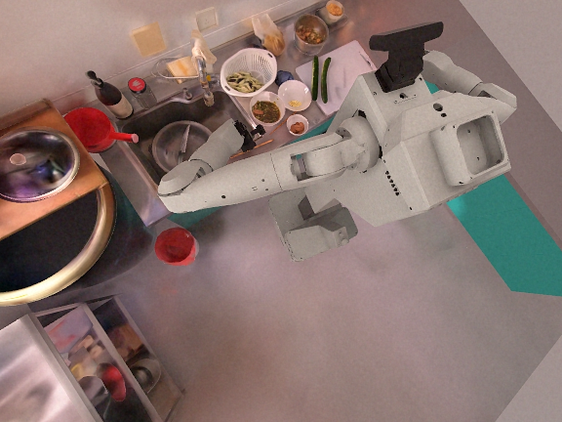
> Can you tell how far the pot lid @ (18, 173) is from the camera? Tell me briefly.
Estimated at 0.99 m.
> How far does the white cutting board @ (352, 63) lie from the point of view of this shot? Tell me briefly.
About 1.50 m.
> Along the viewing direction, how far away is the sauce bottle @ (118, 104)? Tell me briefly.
Close to 1.20 m.
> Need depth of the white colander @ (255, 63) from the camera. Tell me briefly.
About 1.41 m.
